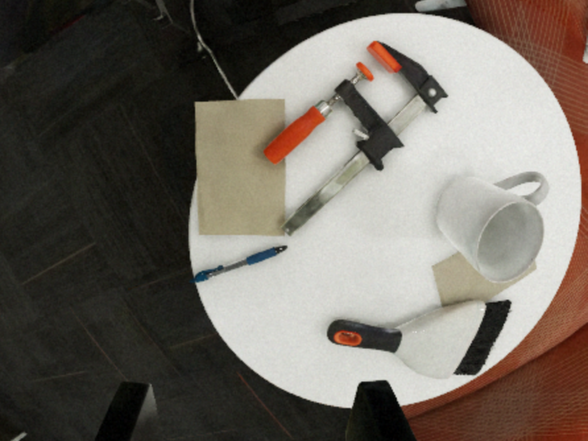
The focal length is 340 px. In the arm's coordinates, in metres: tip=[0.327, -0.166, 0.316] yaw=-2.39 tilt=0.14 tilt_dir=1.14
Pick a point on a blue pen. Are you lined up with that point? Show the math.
Blue pen: at (228, 268)
Spot straight below the gripper: (288, 164)
Offset right in the image ≈ -0.071 m
Offset up in the image ≈ -0.135 m
Image right, in the arm's axes = (cos(yaw), sin(yaw)) = (cos(-2.39), sin(-2.39)) = (-0.731, -0.683)
Image up, in the arm's axes = (-sin(yaw), cos(yaw)) = (0.683, -0.731)
Move = offset right × image right + offset up × image up = -0.071 × (-0.731, -0.683) + (-0.135) × (0.683, -0.731) = (-0.040, 0.147) m
Target = tip + move = (0.327, -0.166) + (-0.040, 0.147) = (0.287, -0.019) m
Distance to move = √((-0.040)² + 0.147²) = 0.152 m
Lined up (within 0.02 m)? 0.152 ≥ 0.02, so no
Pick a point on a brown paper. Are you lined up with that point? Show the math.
Brown paper: at (247, 128)
Spot straight below the gripper: (288, 164)
Offset right in the image ≈ -0.049 m
Offset up in the image ≈ 0.042 m
Image right, in the arm's axes = (cos(yaw), sin(yaw)) = (cos(-2.39), sin(-2.39)) = (-0.731, -0.683)
Image up, in the arm's axes = (-sin(yaw), cos(yaw)) = (0.683, -0.731)
Move = offset right × image right + offset up × image up = -0.049 × (-0.731, -0.683) + 0.042 × (0.683, -0.731) = (0.065, 0.003) m
Target = tip + move = (0.327, -0.166) + (0.065, 0.003) = (0.392, -0.163) m
Distance to move = √(0.065² + 0.003²) = 0.065 m
Lined up (within 0.02 m)? 0.065 ≥ 0.02, so no
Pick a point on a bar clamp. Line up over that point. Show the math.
Bar clamp: at (372, 152)
Spot straight below the gripper: (288, 164)
Offset right in the image ≈ 0.095 m
Offset up in the image ≈ 0.021 m
Image right, in the arm's axes = (cos(yaw), sin(yaw)) = (cos(-2.39), sin(-2.39)) = (-0.731, -0.683)
Image up, in the arm's axes = (-sin(yaw), cos(yaw)) = (0.683, -0.731)
Move = offset right × image right + offset up × image up = 0.095 × (-0.731, -0.683) + 0.021 × (0.683, -0.731) = (-0.055, -0.080) m
Target = tip + move = (0.327, -0.166) + (-0.055, -0.080) = (0.272, -0.246) m
Distance to move = √((-0.055)² + (-0.080)²) = 0.097 m
Lined up before moving (within 0.02 m)? 0.097 ≥ 0.02, so no
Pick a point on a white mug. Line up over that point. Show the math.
White mug: at (464, 213)
Spot straight below the gripper: (288, 164)
Offset right in the image ≈ 0.188 m
Offset up in the image ≈ -0.028 m
Image right, in the arm's axes = (cos(yaw), sin(yaw)) = (cos(-2.39), sin(-2.39)) = (-0.731, -0.683)
Image up, in the arm's axes = (-sin(yaw), cos(yaw)) = (0.683, -0.731)
Move = offset right × image right + offset up × image up = 0.188 × (-0.731, -0.683) + (-0.028) × (0.683, -0.731) = (-0.157, -0.108) m
Target = tip + move = (0.327, -0.166) + (-0.157, -0.108) = (0.170, -0.274) m
Distance to move = √((-0.157)² + (-0.108)²) = 0.191 m
Lined up before moving (within 0.02 m)? 0.191 ≥ 0.02, so no
